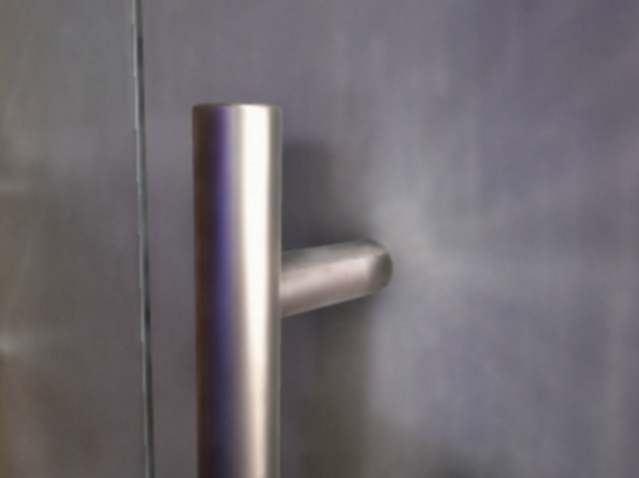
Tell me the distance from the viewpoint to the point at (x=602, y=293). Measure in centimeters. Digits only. 7.2
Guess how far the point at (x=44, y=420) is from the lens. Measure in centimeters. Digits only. 22.9
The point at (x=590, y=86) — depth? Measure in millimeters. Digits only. 70
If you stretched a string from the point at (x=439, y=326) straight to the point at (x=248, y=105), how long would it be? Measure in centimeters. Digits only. 4.7
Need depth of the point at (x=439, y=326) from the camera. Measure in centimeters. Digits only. 9.0
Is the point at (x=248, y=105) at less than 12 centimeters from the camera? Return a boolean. True
